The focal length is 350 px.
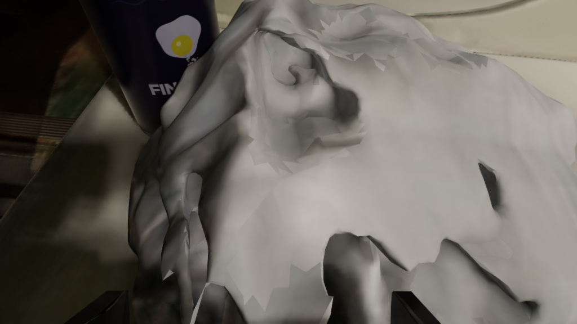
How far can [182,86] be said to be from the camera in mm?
223

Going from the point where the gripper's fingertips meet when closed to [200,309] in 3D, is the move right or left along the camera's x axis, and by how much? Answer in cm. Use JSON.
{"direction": "left", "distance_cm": 2.8}

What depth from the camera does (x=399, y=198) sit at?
0.416 ft

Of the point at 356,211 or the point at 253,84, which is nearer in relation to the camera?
the point at 356,211

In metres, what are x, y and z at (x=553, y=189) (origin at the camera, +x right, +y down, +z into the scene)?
(0.151, 0.016, 0.202)

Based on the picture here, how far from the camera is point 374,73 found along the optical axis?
0.156 metres

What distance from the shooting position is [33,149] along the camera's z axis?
4.177ft

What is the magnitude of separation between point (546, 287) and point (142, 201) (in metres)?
0.204

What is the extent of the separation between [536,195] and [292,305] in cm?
16.1

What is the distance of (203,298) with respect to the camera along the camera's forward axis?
6.02 inches

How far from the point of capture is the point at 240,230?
3.85 inches

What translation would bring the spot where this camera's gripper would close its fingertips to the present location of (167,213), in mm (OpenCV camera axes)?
(-42, -31, 17)

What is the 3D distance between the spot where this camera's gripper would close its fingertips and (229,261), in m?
0.049

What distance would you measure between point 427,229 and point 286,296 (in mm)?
60

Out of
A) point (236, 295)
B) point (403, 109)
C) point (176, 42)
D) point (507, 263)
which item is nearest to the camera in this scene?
point (236, 295)

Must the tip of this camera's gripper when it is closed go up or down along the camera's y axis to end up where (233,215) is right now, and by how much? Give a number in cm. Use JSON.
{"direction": "up", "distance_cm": 3.8}

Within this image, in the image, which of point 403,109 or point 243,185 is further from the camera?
point 403,109

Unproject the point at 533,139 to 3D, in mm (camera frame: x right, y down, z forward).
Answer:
(161, -15, 233)

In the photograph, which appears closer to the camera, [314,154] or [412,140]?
[314,154]

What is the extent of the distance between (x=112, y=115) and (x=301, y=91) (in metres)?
0.200

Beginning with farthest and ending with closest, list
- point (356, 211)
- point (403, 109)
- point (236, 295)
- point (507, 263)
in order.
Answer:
1. point (403, 109)
2. point (507, 263)
3. point (356, 211)
4. point (236, 295)

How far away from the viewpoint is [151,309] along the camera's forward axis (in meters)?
0.170

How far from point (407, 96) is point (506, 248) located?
0.078 meters

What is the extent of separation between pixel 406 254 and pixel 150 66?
0.656 feet

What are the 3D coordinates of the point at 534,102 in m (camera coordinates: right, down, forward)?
(0.170, -0.041, 0.244)

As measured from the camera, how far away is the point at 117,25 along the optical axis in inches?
8.34

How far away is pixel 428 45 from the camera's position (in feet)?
0.807
